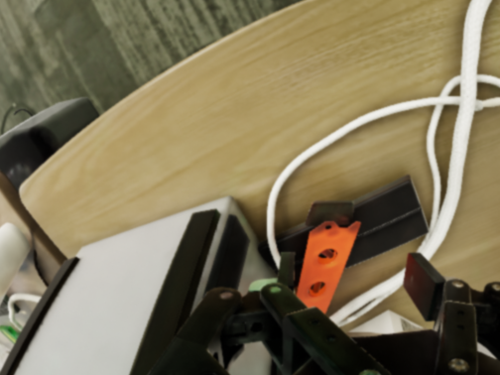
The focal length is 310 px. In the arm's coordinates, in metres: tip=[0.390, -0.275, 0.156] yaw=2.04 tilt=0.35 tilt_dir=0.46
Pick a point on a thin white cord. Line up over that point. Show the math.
Thin white cord: pixel (425, 101)
Going straight down, the gripper lands at: (333, 174)
Error right in the image ≈ 0.061 m
Error up in the image ≈ 0.071 m
Image right, in the arm's axes = (cos(yaw), sin(yaw)) = (cos(2.04), sin(2.04)) = (-0.452, 0.892)
Image up, in the arm's axes = (-sin(yaw), cos(yaw)) = (-0.892, -0.452)
Move = error right * image right + error up * image up = 0.061 * (-0.452, 0.892) + 0.071 * (-0.892, -0.452) = (-0.091, 0.022) m
New position = tip + move = (0.390, -0.275) + (-0.091, 0.022) = (0.299, -0.253) m
Distance to move = sqrt((-0.091)^2 + 0.022^2) = 0.094 m
Lined up to begin with (within 0.02 m)? 0.094 >= 0.02, so no
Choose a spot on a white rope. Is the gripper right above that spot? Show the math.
White rope: pixel (469, 83)
Going straight down, the gripper lands at: (333, 174)
Error right in the image ≈ 0.090 m
Error up in the image ≈ 0.092 m
Image right, in the arm's axes = (cos(yaw), sin(yaw)) = (cos(2.04), sin(2.04)) = (-0.452, 0.892)
Image up, in the arm's axes = (-sin(yaw), cos(yaw)) = (-0.892, -0.452)
Move = error right * image right + error up * image up = 0.090 * (-0.452, 0.892) + 0.092 * (-0.892, -0.452) = (-0.123, 0.039) m
New position = tip + move = (0.390, -0.275) + (-0.123, 0.039) = (0.267, -0.236) m
Distance to move = sqrt((-0.123)^2 + 0.039^2) = 0.129 m
Lined up (within 0.02 m)? 0.129 >= 0.02, so no
